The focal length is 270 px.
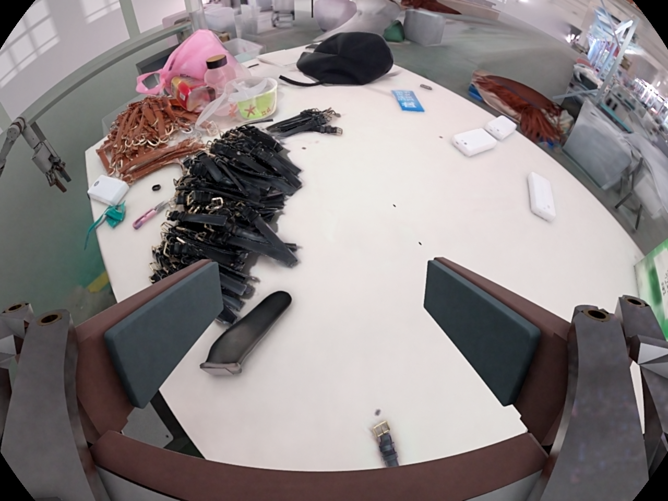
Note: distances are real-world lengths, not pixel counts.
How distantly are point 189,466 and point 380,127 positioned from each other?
773 millimetres

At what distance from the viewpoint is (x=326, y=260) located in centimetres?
47.3

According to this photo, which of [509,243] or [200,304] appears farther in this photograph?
[509,243]

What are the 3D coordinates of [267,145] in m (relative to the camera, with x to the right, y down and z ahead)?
(-0.153, -0.241, 0.575)

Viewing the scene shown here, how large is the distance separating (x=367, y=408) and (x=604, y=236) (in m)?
0.87

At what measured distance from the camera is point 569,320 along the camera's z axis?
413 millimetres

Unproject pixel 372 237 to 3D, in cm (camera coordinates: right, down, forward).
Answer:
(7.2, -2.5, 50.0)

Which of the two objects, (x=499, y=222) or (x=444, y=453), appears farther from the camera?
(x=499, y=222)

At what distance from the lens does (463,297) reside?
6.8cm

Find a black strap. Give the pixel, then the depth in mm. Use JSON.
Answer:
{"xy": [271, 235], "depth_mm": 461}

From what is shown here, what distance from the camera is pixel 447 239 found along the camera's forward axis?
50.4 cm

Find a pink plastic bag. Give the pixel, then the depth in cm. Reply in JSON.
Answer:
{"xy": [195, 59], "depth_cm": 57.5}

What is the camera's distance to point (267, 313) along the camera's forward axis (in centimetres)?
39.0

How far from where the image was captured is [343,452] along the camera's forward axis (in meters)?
0.31

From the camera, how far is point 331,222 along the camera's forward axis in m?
0.51

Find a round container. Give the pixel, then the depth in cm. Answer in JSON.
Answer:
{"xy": [239, 105], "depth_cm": 60.5}

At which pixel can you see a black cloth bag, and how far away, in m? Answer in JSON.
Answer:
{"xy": [331, 61], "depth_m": 0.823}

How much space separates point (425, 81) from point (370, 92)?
0.29 metres

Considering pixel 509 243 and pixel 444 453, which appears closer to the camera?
pixel 444 453

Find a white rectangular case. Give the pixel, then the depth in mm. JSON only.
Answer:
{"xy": [544, 202], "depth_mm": 542}

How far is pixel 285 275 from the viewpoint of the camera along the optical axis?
455mm

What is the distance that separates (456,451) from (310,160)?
65.0 centimetres
